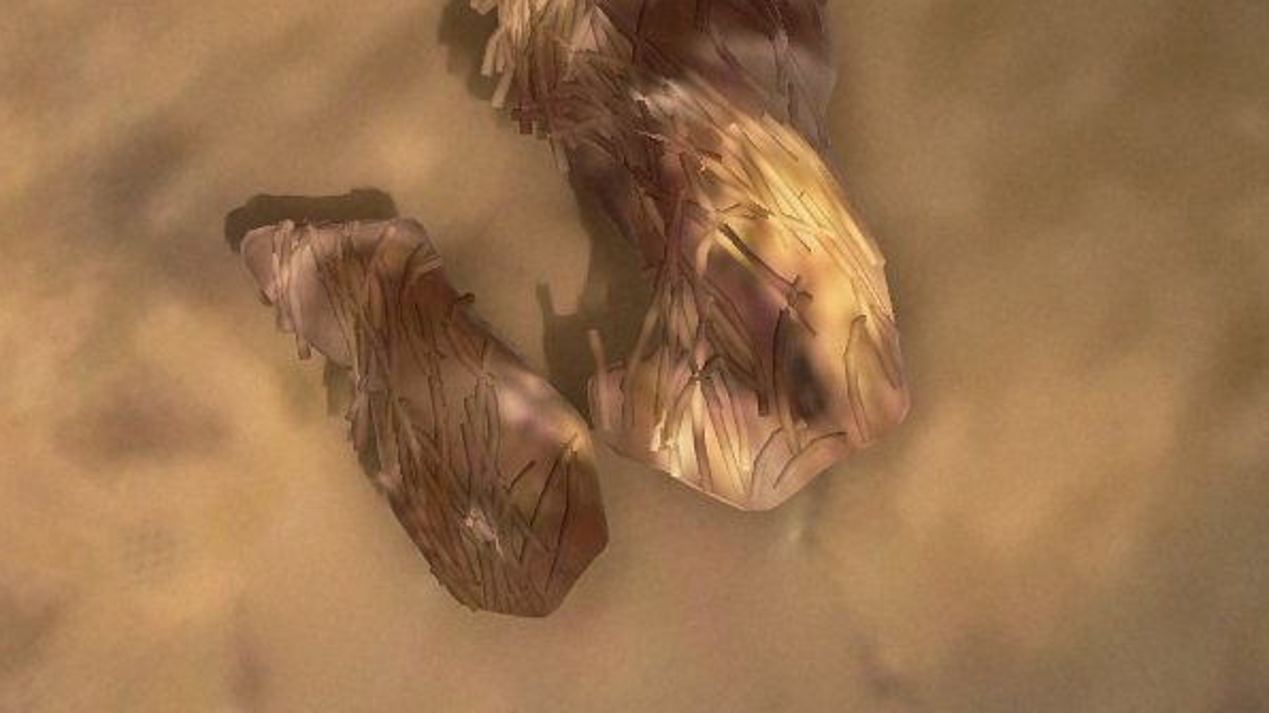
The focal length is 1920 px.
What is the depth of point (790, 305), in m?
0.174
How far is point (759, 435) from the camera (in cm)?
17.7
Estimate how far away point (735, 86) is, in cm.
17.2
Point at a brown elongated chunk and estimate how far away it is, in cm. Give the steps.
Position in the image: (486, 439)
Endpoints: (338, 221), (566, 593)
Size in the image = √((566 − 338)² + (593 − 221)²) = 436 px
Real size ≈ 4.0 cm
Depth = focal length × real size ÷ size in the image = 1920 × 4.0 ÷ 436 = 17.6 cm
